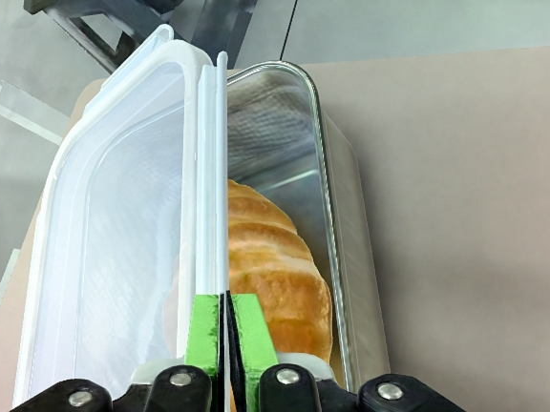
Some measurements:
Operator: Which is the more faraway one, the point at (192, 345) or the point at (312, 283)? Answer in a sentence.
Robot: The point at (312, 283) is deeper.
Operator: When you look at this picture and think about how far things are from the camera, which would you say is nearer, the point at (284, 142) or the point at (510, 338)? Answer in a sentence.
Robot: I'd say the point at (510, 338).
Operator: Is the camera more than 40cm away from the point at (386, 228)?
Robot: no
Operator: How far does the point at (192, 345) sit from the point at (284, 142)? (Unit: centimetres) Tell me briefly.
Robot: Approximately 18.3cm.
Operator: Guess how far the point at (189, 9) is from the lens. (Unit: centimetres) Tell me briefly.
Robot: Roughly 189.1cm.
